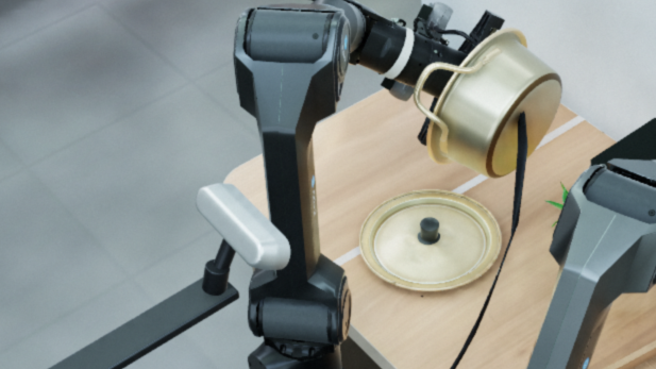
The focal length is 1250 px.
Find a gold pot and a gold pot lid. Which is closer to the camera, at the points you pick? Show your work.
Gold pot: at (488, 111), depth ≈ 127.3 cm
Gold pot lid: at (405, 233), depth ≈ 149.7 cm
Compare the depths: 127.3 < 149.7
Closer: gold pot
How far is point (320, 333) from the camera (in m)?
1.237
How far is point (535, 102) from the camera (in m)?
1.299
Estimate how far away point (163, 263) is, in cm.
255.5
